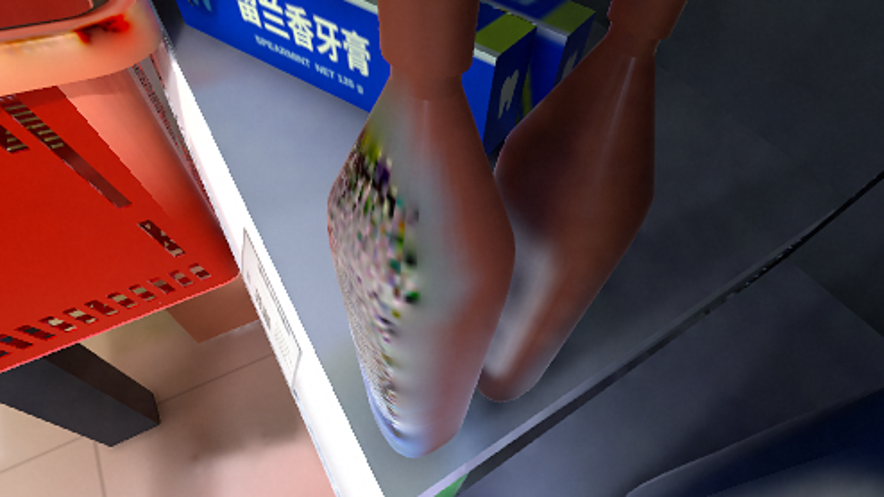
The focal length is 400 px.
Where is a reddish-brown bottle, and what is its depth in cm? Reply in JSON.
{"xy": [433, 181], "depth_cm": 4.1}
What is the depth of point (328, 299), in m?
0.14
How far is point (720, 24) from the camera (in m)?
0.25
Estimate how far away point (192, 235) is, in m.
0.30
